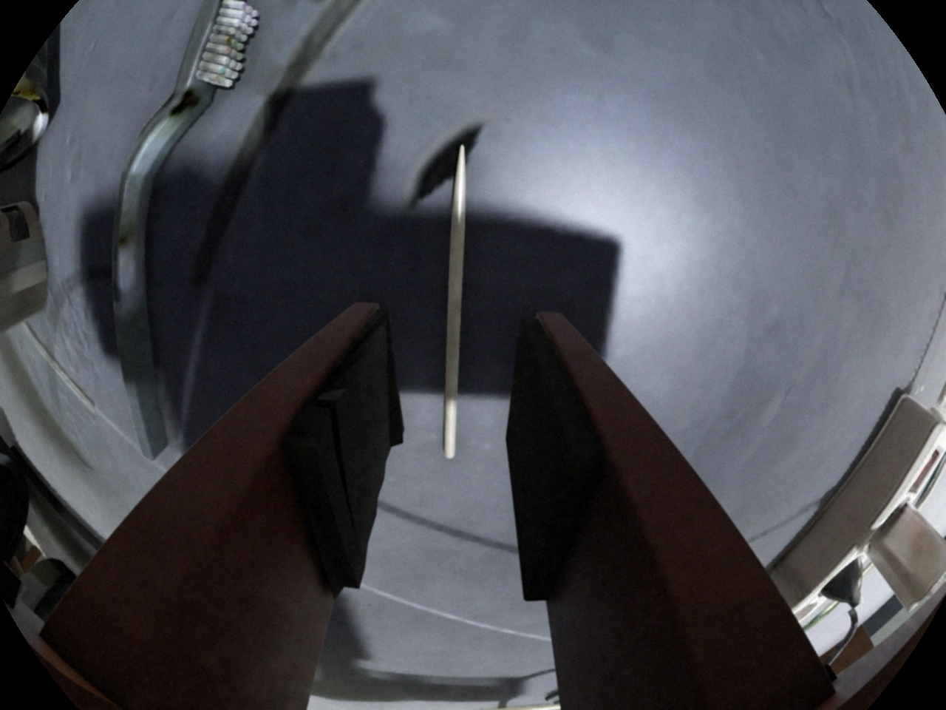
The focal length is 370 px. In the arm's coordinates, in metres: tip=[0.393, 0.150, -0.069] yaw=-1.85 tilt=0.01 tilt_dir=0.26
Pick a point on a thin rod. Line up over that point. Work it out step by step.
Thin rod: at (450, 389)
Where the gripper would land: (460, 328)
Gap right in the image ≈ -0.002 m
Gap up in the image ≈ -0.015 m
Image right, in the arm's axes = (cos(yaw), sin(yaw)) = (cos(-1.85), sin(-1.85)) = (-0.276, -0.961)
Image up, in the arm's axes = (-sin(yaw), cos(yaw)) = (0.961, -0.276)
Move = gap right × image right + gap up × image up = -0.002 × (-0.276, -0.961) + (-0.015) × (0.961, -0.276) = (-0.014, 0.006) m
Target = tip + move = (0.393, 0.150) + (-0.014, 0.006) = (0.379, 0.156) m
Length of the move = √((-0.014)² + 0.006²) = 0.015 m
Lined up before the move (within 0.02 m)? 0.015 < 0.02, so yes
